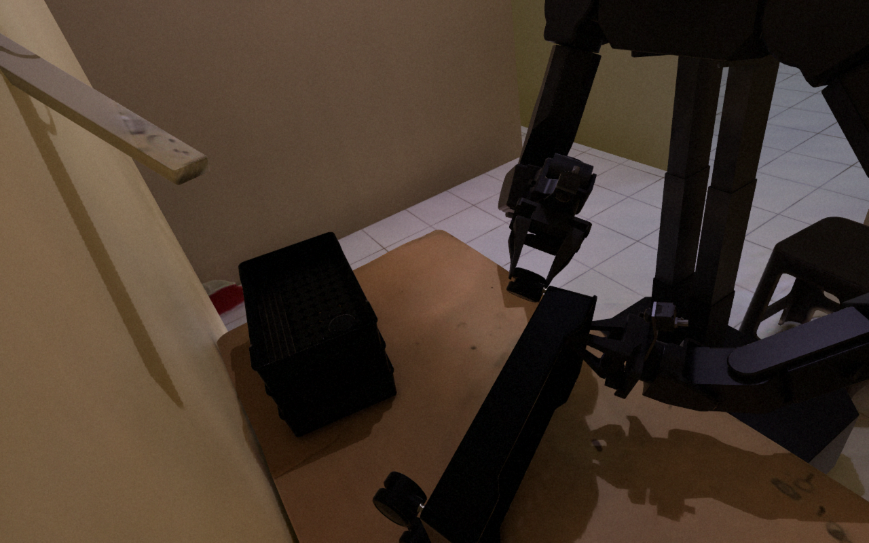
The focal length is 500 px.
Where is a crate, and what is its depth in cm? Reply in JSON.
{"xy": [280, 373], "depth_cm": 73.2}
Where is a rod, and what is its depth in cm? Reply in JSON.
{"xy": [265, 296], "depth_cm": 93.3}
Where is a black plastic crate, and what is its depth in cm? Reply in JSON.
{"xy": [555, 370], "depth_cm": 74.6}
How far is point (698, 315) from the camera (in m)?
1.088
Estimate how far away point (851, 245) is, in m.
1.334
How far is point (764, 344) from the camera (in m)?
0.589
